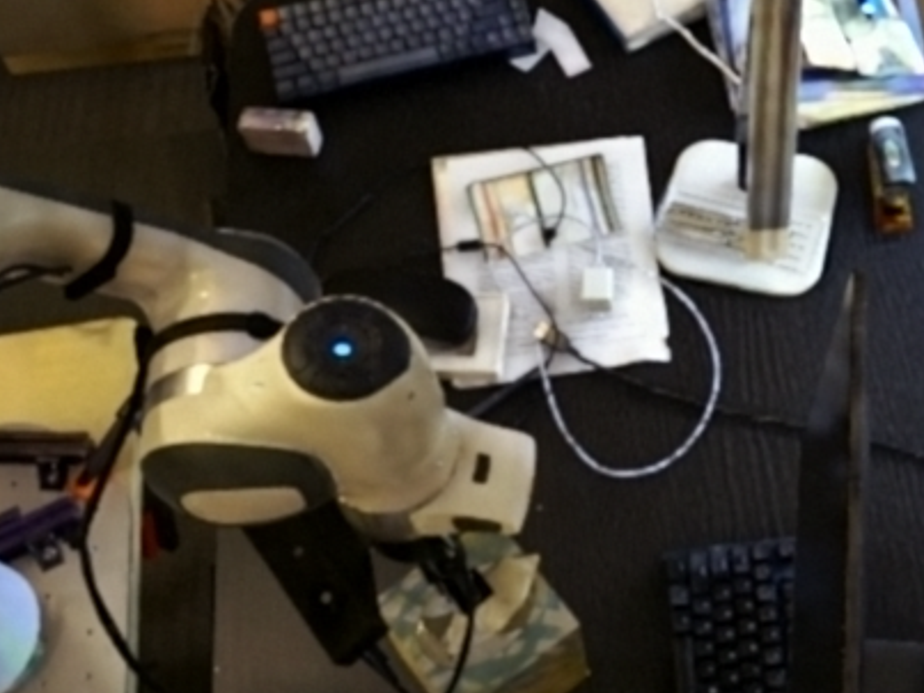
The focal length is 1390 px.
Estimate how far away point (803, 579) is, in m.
1.093
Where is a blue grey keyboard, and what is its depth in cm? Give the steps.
Position in the image: (482, 35)
Opposite edges: (268, 64), (524, 3)
Apparent size = √((524 − 268)² + (64 − 3)²) = 263 px
Actual size ≈ 30.2 cm
Depth = focal length × actual size / apparent size = 1390 × 30.2 / 263 = 159.6 cm
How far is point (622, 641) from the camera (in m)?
1.253
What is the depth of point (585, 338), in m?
1.421
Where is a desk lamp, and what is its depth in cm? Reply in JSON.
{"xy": [778, 35], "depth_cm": 119.1}
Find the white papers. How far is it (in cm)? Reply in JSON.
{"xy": [620, 333], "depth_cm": 142.1}
